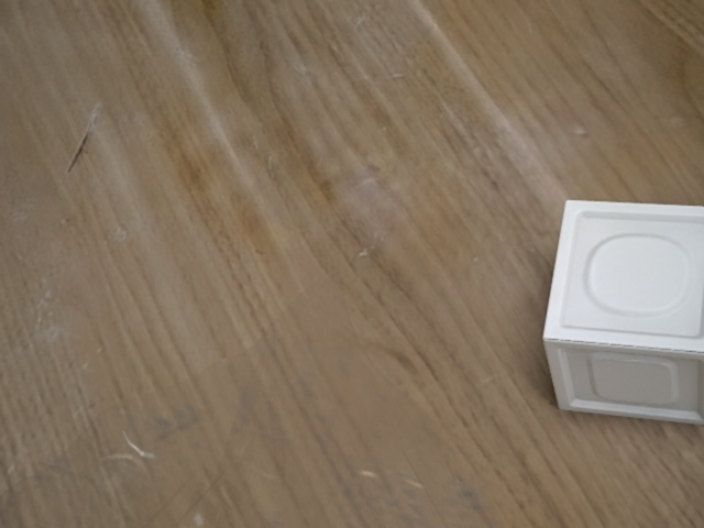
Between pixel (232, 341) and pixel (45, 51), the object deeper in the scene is pixel (45, 51).
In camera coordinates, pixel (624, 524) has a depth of 14.5 inches.
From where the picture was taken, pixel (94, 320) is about 18.4 inches away.
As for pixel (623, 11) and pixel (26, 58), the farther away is pixel (26, 58).
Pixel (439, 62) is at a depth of 19.5 inches.
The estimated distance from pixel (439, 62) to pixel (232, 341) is 6.1 inches.
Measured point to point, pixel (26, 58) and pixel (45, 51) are 0.4 inches apart.
